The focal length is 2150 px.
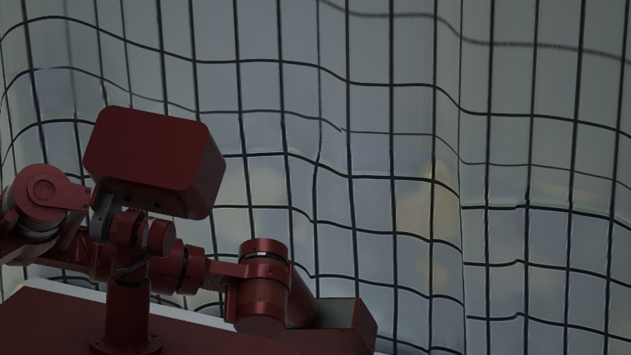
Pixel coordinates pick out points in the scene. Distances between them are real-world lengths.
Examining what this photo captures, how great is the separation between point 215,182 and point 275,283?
0.48 meters

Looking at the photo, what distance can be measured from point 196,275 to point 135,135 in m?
0.49

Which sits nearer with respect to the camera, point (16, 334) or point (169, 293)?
point (16, 334)

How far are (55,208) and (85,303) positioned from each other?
23.0 cm

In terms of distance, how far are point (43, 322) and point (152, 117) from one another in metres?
0.23

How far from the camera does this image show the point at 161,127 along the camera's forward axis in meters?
1.93

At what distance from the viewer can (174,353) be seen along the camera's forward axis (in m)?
1.96

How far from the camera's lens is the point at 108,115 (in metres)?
1.94

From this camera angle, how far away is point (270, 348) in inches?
78.31

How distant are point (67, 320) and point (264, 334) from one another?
45.2cm

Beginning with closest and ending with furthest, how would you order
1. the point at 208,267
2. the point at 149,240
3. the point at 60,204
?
the point at 149,240
the point at 60,204
the point at 208,267

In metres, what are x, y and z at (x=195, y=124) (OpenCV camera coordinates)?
(-0.107, -0.047, 1.923)

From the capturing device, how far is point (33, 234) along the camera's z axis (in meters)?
2.28

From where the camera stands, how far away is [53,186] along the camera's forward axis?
89.17 inches

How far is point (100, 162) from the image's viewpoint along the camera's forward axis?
1.93 m

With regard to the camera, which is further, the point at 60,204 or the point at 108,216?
the point at 60,204

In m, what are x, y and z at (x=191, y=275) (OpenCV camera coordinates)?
(-0.138, 0.109, 2.394)

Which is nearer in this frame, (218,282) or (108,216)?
(108,216)

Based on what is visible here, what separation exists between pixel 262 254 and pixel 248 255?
0.02 metres

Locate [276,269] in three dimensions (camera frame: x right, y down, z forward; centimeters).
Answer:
(-4.4, 10.3, 242.3)

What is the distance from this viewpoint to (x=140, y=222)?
6.320 feet

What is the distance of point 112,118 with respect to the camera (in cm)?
194.1

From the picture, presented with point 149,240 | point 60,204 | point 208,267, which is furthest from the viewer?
point 208,267
